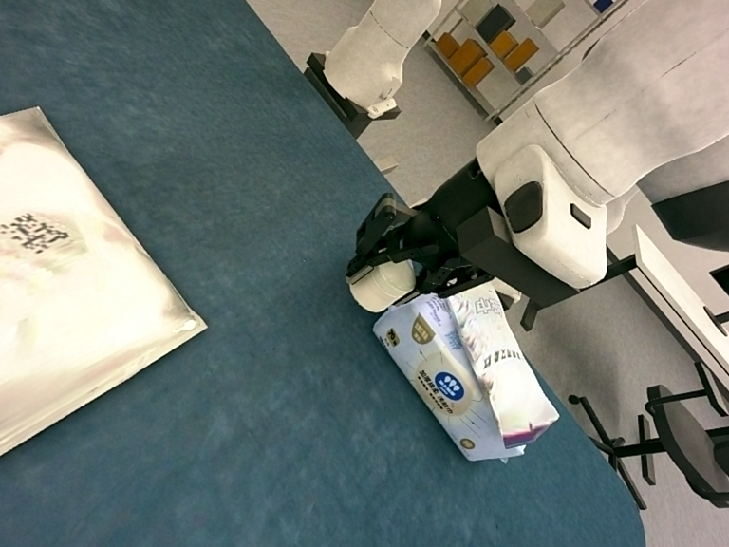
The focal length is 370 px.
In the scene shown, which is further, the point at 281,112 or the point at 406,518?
the point at 281,112

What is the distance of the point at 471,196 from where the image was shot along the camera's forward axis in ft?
0.93

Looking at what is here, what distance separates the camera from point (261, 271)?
1.434 ft

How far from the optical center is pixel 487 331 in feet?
1.52

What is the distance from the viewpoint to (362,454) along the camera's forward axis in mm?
405

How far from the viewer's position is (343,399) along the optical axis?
16.68 inches

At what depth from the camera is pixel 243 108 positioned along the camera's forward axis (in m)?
0.57

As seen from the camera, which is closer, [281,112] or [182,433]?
[182,433]

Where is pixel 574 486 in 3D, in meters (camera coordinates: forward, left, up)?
(0.637, -0.332, -0.341)

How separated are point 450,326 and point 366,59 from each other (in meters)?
0.57

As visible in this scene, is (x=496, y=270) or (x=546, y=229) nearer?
(x=546, y=229)

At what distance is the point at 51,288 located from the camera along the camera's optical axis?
0.25m

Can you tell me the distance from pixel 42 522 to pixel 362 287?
30.0 cm

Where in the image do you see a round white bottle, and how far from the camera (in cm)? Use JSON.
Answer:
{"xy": [373, 303], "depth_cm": 38.1}

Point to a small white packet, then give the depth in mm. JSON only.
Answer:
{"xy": [525, 418], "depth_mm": 442}

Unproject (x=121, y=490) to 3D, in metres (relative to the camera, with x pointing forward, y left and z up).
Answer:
(0.254, 0.179, -0.160)

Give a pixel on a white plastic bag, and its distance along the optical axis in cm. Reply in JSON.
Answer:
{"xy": [9, 232], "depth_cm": 24.9}

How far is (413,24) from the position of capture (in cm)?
69.7

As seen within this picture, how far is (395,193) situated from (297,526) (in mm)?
588

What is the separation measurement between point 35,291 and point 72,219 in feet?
0.23
